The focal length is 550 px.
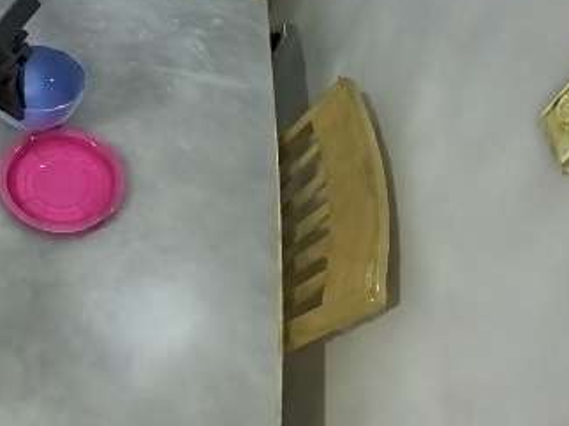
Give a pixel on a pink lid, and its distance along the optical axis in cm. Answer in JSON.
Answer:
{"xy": [88, 176], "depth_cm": 74.4}

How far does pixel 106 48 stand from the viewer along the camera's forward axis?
91.9cm

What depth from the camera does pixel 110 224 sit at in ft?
2.361

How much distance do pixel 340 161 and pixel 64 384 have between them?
52.6cm

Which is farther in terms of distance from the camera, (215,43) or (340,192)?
(215,43)

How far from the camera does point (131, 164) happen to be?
0.792 m

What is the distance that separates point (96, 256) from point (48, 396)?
20.3 cm

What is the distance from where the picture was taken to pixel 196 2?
110.9cm

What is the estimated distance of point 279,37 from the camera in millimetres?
1650

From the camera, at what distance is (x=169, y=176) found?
2.654 feet

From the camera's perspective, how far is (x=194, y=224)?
77.9cm

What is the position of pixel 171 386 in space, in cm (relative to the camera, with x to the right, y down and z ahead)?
(-13.1, 21.2, 63.0)

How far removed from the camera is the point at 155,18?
3.360 ft

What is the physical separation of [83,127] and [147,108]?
120 millimetres

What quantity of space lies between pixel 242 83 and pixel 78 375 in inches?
24.56

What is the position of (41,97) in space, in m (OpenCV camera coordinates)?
(-0.371, -0.185, 0.775)
